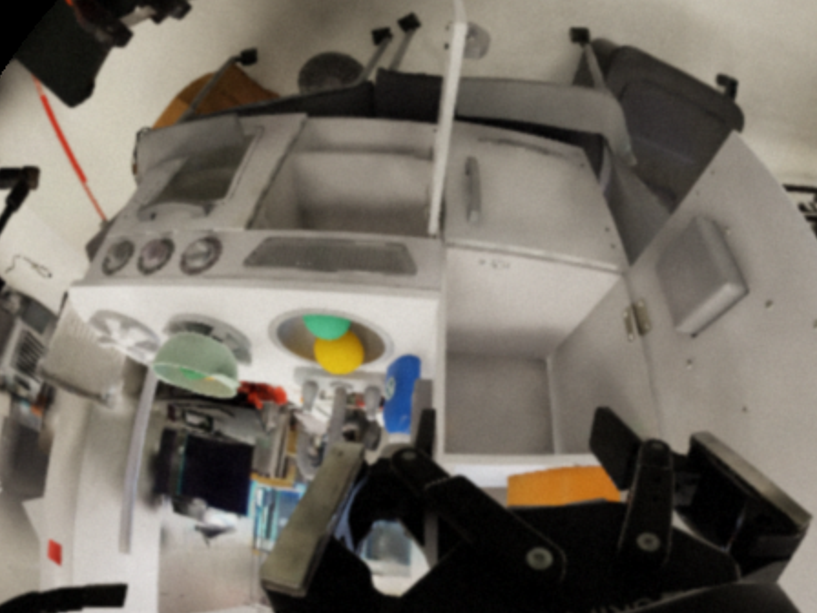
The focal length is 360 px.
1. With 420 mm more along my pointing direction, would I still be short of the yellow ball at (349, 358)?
No.
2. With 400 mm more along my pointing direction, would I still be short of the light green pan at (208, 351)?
No.
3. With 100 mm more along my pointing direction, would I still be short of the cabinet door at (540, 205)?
Yes.
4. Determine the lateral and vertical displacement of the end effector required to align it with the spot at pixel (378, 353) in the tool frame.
125 mm left, 54 mm down.
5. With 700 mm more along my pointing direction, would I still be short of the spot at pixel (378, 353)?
No.
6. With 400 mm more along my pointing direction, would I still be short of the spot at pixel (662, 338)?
No.
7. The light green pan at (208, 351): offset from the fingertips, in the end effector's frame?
299 mm left, 16 mm down, 178 mm forward.
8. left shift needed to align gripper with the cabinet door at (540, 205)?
No.
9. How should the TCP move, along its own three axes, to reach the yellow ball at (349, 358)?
158 mm left, 54 mm down, 283 mm forward.
